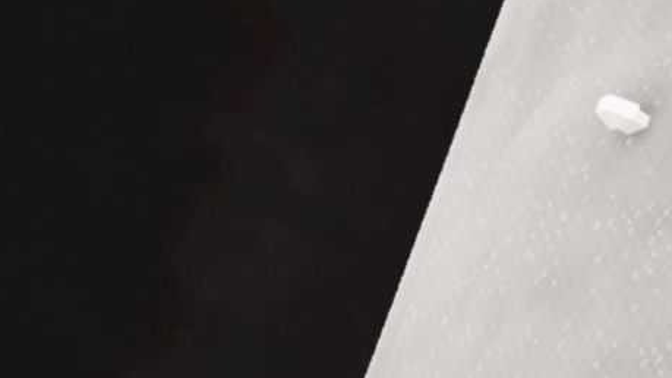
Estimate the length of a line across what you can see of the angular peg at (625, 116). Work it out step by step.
Actual span ≈ 2.8 cm
Edge pixels: (597, 106), (646, 125)
Apparent span = sqrt((646 - 597)^2 + (125 - 106)^2) = 53 px
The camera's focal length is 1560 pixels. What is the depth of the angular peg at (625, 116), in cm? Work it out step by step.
Depth = focal length * actual span / apparent span = 1560 * 2.8 / 53 = 82.4 cm
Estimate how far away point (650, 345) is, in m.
0.731
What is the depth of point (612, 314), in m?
0.776
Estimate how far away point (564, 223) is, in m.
0.871
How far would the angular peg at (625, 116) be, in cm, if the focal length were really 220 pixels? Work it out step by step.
Depth = focal length * actual span / apparent span = 220 * 2.8 / 53 = 11.6 cm
